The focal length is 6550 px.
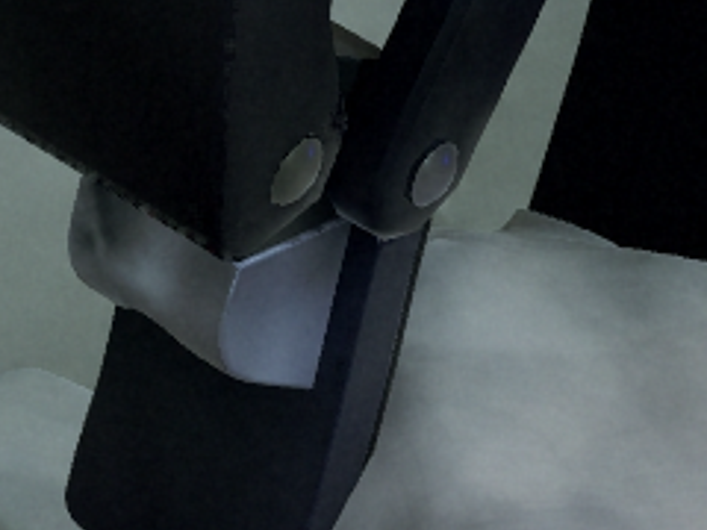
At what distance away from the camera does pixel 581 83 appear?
523mm

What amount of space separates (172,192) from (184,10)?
16 millimetres

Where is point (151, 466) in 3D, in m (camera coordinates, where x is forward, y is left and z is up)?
(0.484, 0.015, -0.015)

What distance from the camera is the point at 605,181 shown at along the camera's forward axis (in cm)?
52.4

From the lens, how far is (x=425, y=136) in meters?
0.456

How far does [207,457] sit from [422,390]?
0.017 meters

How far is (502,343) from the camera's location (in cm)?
48.6

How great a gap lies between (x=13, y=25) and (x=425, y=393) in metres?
0.055

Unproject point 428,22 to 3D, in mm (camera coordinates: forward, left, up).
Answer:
(452, -5, 17)

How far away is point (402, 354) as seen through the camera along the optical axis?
0.483 m

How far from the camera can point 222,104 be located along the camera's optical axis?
1.413ft

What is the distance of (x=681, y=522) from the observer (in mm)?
480

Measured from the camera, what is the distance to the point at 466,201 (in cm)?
87.3

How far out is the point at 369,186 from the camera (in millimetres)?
455

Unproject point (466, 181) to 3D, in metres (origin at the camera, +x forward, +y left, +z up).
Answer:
(0.874, -0.015, 0.011)

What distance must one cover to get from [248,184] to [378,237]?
0.97 inches
